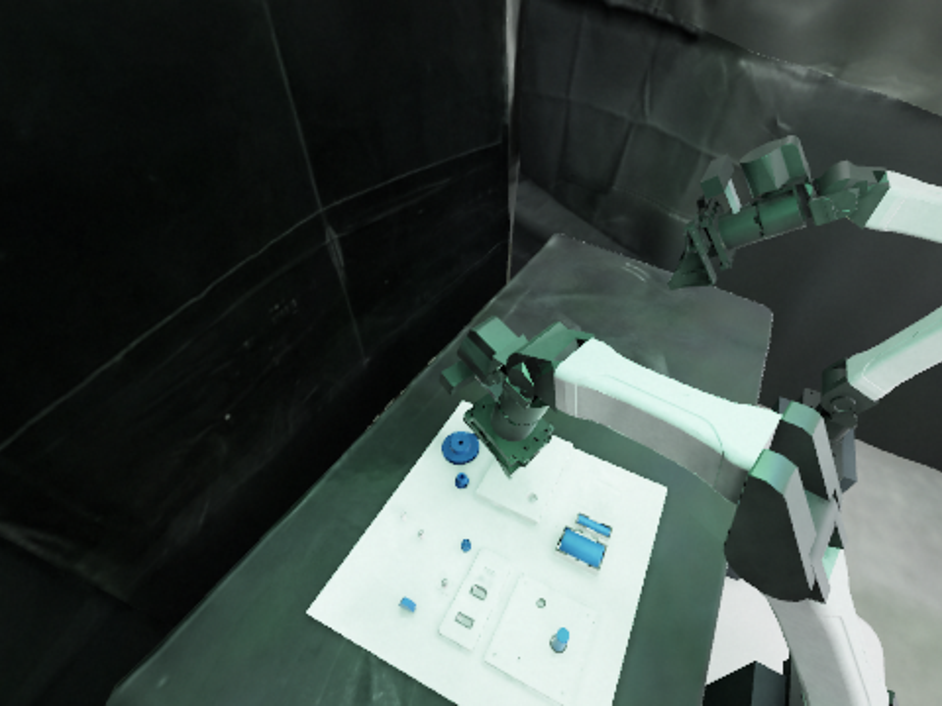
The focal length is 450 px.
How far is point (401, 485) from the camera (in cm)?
70.1
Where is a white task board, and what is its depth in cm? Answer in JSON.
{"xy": [501, 605], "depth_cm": 59.7}
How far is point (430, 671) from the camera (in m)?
0.539
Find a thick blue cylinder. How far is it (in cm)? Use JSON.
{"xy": [570, 544], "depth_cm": 63.0}
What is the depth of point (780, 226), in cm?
62.5
